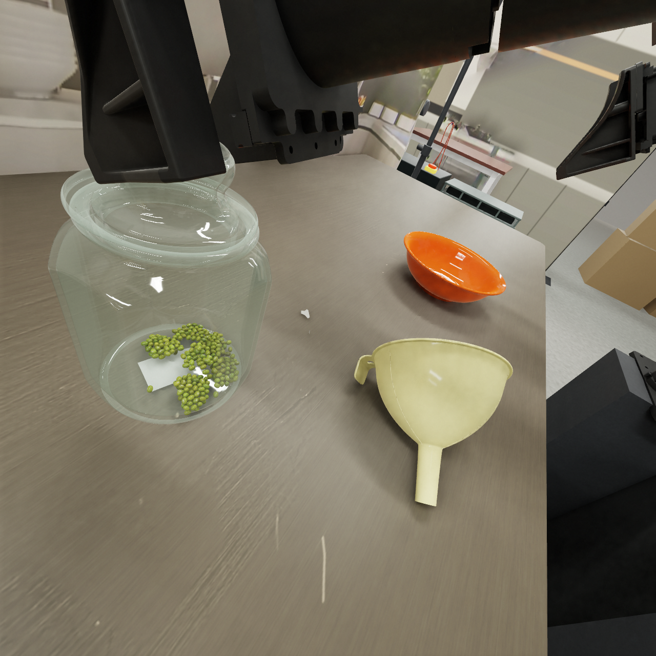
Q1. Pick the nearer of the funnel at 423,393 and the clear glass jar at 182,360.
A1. The clear glass jar

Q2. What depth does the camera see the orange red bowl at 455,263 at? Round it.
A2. 56 centimetres

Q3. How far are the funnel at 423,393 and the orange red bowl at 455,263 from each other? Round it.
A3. 40 centimetres

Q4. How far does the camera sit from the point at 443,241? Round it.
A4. 56 centimetres

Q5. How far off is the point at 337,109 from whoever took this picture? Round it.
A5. 12 centimetres

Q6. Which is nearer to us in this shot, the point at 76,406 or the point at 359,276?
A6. The point at 76,406

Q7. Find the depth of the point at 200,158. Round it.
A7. 10 centimetres

